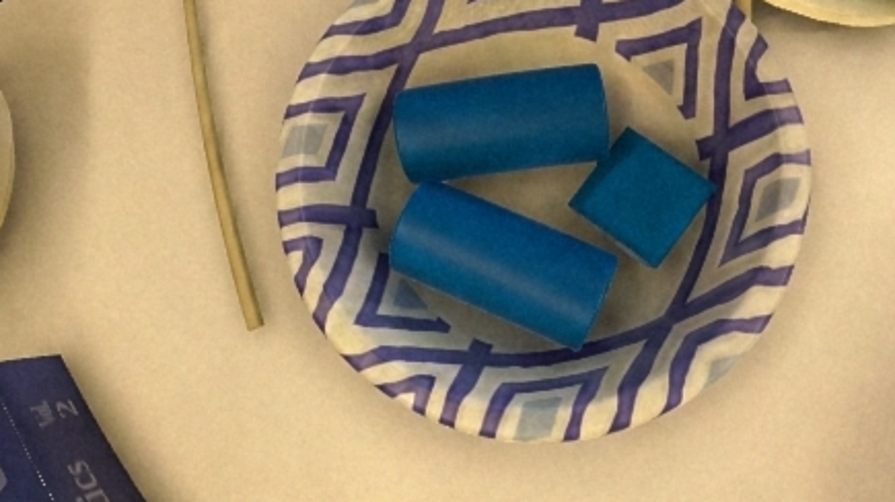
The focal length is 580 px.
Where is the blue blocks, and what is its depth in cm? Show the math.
Pixel: (568, 97)
Opposite edges: (395, 137), (606, 110)
Apparent size = sqrt((606 - 395)**2 + (137 - 110)**2) = 213 px
Physical size ~ 5.9 cm
Distance from the camera = focal length * physical size / apparent size = 580 * 5.9 / 213 = 16.1 cm
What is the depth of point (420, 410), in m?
0.149
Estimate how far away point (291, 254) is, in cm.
15.1
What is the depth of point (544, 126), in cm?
15.3
